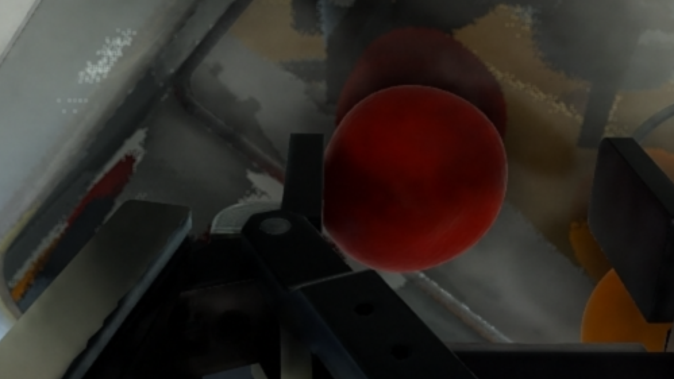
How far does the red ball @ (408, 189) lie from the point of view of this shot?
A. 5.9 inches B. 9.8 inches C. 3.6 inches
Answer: A
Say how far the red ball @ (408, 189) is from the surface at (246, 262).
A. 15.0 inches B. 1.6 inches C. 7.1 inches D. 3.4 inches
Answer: B
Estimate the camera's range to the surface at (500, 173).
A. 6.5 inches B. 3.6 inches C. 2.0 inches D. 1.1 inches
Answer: A
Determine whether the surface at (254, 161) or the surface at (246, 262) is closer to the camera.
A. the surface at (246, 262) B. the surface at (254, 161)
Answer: A
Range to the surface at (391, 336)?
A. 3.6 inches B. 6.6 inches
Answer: A
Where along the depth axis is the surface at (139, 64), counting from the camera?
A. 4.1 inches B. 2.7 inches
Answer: A
